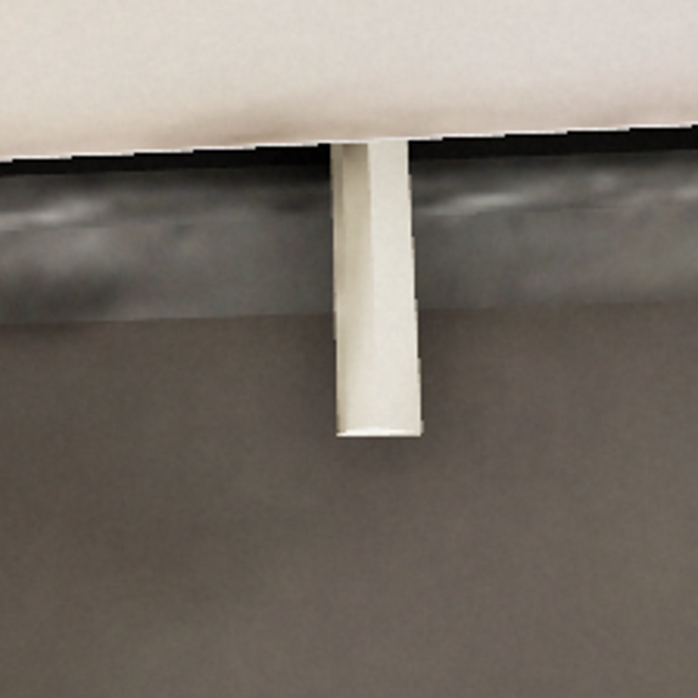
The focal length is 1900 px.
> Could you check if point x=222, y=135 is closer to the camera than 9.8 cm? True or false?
false
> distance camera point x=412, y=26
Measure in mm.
Approximately 164 mm.
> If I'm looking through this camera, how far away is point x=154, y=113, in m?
It's about 0.174 m away.
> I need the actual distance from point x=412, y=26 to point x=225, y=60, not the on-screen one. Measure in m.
roughly 0.017 m
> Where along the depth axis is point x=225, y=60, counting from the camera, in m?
It's roughly 0.167 m from the lens.
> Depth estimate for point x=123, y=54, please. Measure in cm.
Roughly 16.5 cm from the viewpoint.
